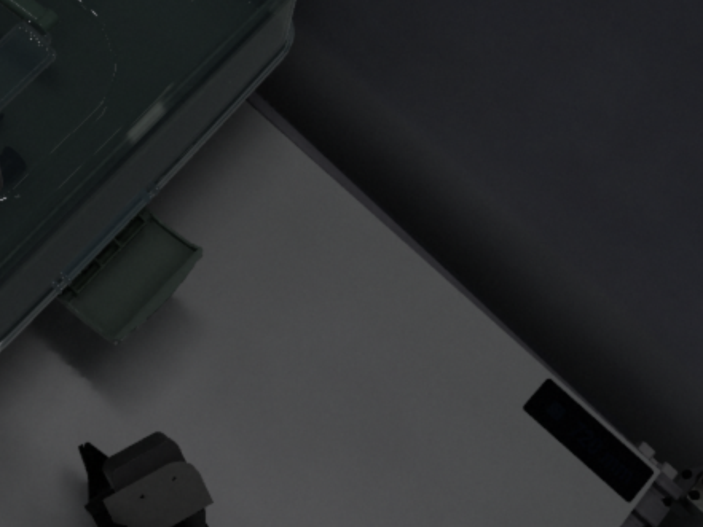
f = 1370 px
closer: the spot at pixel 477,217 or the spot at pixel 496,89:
The spot at pixel 496,89
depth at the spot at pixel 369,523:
101.8 cm
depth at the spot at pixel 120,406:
99.3 cm
